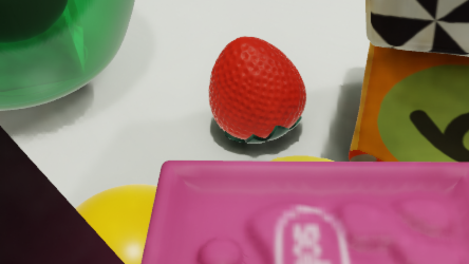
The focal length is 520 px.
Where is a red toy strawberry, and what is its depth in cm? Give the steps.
Location: (257, 104)
Endpoints: (226, 45), (281, 136)
Apparent span = √((281 - 226)² + (136 - 45)²) = 106 px
Actual span ≈ 4.7 cm
Depth = focal length × actual span / apparent span = 520 × 4.7 / 106 = 23.1 cm
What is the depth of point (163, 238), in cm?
7.7
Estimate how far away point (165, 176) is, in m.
0.09
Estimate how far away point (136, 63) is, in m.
0.30
